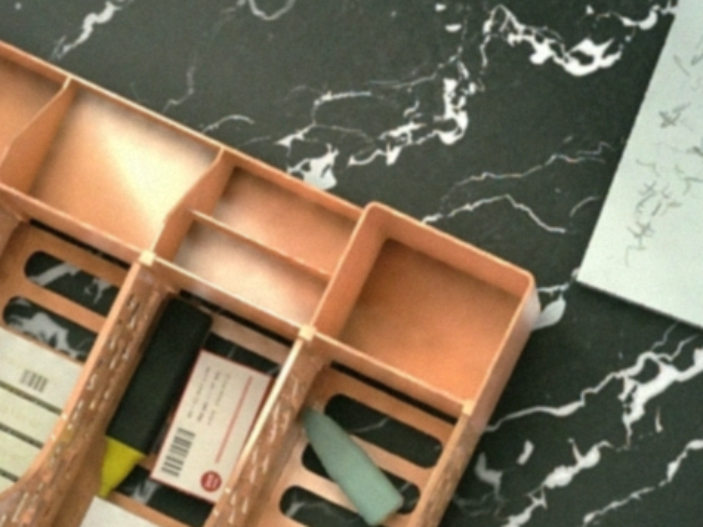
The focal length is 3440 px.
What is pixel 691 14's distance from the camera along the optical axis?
1.63 metres

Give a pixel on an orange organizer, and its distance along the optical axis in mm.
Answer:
(236, 230), 1585 mm

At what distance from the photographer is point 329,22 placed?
165.9 cm

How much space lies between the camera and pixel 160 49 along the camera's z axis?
1.66m

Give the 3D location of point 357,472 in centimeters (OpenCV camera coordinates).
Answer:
(0.3, 9.8, 160.5)

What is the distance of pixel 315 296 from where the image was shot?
1601mm

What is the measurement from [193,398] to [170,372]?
0.02m

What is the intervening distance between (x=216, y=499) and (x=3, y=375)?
117 mm

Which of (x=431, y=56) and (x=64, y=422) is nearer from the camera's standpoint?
(x=64, y=422)

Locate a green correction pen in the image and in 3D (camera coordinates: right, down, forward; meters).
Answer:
(347,459), at (-0.002, 0.092, 1.607)

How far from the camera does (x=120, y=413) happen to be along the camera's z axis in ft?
5.31

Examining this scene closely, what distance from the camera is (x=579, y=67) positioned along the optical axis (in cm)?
164.4

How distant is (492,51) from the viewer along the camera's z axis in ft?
5.41

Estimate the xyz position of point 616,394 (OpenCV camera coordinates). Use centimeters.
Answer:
(12.5, 6.2, 161.9)

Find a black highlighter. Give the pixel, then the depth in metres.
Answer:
(150, 395), 1.620 metres

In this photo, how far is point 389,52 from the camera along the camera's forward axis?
1654mm

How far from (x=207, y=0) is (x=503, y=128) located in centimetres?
15.7
